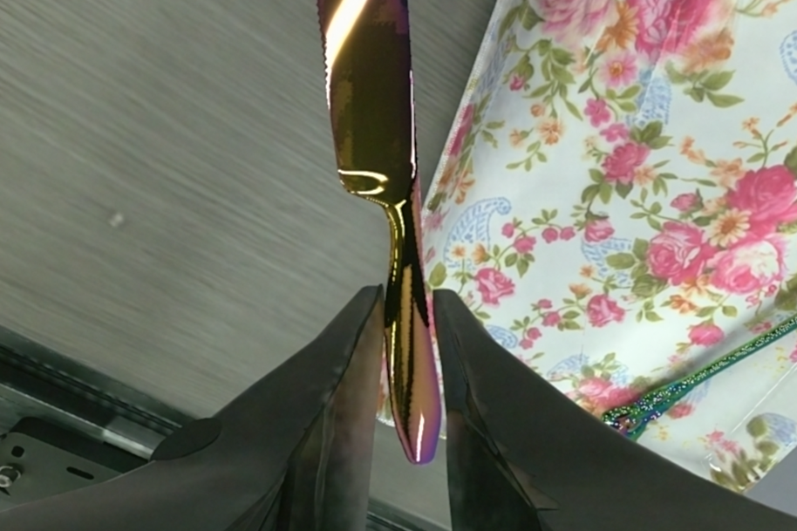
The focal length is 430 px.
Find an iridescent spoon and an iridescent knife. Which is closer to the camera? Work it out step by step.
Iridescent spoon: pixel (646, 402), depth ≈ 21.7 cm
Iridescent knife: pixel (369, 158), depth ≈ 9.9 cm
Depths: 9.9 < 21.7
Answer: iridescent knife
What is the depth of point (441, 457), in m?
0.254
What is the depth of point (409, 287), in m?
0.112
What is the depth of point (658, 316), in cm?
20.1
